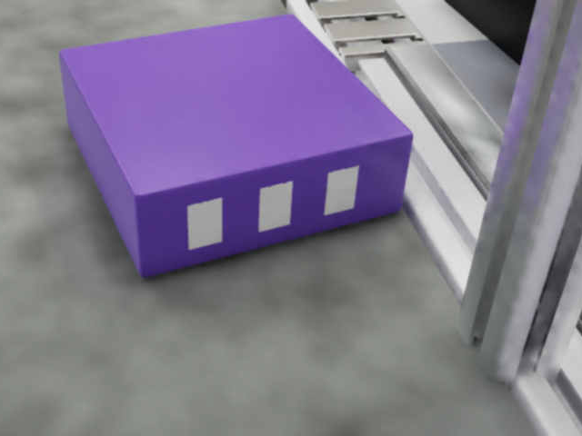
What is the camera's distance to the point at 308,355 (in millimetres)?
313

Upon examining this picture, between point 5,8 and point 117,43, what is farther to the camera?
point 5,8

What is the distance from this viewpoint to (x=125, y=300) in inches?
12.99

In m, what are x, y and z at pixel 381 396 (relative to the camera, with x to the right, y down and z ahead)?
(0.032, 0.062, 0.300)

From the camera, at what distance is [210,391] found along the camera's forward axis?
0.297m

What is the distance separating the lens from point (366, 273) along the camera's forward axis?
0.349 meters

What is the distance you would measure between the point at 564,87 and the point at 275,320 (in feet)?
0.464

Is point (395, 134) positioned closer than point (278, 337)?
No

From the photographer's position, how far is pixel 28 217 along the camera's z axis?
36.5 centimetres

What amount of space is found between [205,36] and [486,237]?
184mm

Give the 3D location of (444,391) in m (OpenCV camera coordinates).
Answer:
(0.054, 0.061, 0.303)

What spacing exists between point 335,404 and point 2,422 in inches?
4.37

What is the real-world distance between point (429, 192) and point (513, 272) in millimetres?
134

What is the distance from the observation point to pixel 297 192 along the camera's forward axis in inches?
13.60

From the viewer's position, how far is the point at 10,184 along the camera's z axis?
38.2cm

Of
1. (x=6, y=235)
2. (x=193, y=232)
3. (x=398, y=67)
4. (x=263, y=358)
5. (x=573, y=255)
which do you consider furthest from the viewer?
(x=398, y=67)

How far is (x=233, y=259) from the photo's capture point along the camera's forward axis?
1.153 feet

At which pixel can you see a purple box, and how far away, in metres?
[163,128], 0.347 metres
